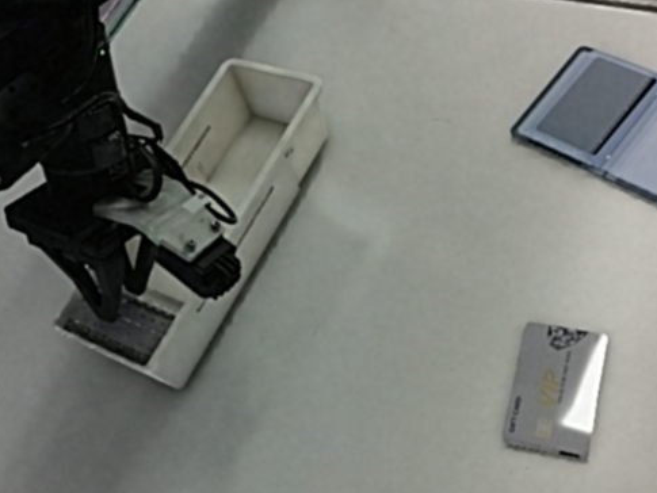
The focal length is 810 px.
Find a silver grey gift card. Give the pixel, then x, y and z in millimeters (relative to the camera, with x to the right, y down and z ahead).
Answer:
[546, 378], at (146, 89, 541)

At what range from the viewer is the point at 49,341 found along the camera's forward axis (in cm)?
67.3

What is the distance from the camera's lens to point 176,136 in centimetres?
66.7

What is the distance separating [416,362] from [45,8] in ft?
1.09

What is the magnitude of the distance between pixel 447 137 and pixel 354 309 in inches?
6.68

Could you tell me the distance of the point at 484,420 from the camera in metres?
0.54

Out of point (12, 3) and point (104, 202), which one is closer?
point (12, 3)

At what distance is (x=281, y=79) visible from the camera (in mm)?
675

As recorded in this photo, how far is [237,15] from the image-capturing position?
820 mm

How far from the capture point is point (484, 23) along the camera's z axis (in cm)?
72.5

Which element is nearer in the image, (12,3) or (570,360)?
(12,3)

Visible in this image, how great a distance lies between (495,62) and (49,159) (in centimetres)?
39.0

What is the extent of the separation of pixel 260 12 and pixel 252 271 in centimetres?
30.0

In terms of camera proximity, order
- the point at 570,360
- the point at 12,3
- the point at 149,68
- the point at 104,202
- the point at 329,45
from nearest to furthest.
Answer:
the point at 12,3
the point at 104,202
the point at 570,360
the point at 329,45
the point at 149,68

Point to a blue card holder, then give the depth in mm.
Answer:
[568, 114], 637 mm

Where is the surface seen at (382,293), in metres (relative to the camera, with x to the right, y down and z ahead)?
(0.041, 0.036, 0.613)

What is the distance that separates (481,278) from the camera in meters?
0.60

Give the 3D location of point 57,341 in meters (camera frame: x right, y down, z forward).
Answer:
(-0.227, 0.080, 0.671)

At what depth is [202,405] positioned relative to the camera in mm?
604
